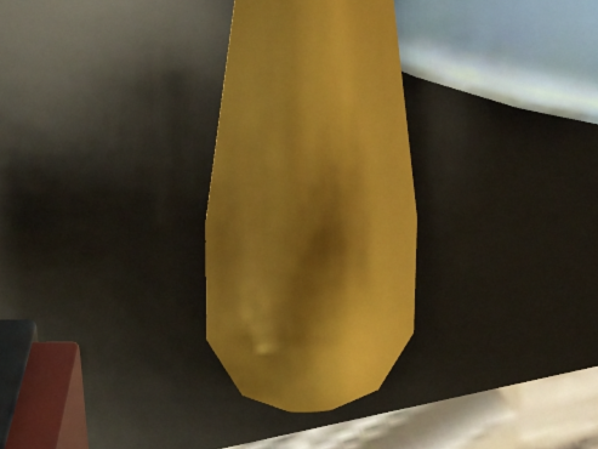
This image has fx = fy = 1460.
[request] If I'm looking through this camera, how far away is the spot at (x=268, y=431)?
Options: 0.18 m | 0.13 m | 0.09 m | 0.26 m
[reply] 0.18 m
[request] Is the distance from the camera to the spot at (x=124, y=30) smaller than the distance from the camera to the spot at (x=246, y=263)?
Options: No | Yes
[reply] No
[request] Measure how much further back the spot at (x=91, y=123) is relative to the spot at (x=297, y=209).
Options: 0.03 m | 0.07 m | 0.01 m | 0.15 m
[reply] 0.03 m
